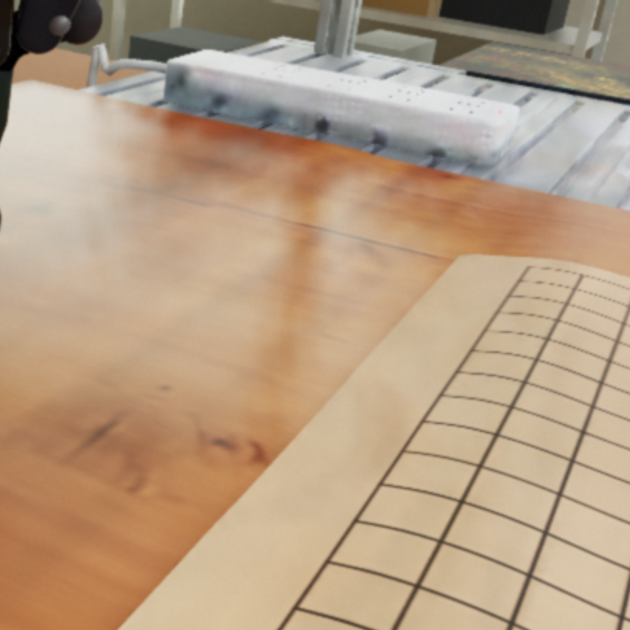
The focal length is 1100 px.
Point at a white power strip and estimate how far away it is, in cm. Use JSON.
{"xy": [184, 85], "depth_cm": 76.9}
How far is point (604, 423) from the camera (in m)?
0.365
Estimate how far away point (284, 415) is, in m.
0.368
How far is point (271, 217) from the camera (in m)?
0.563
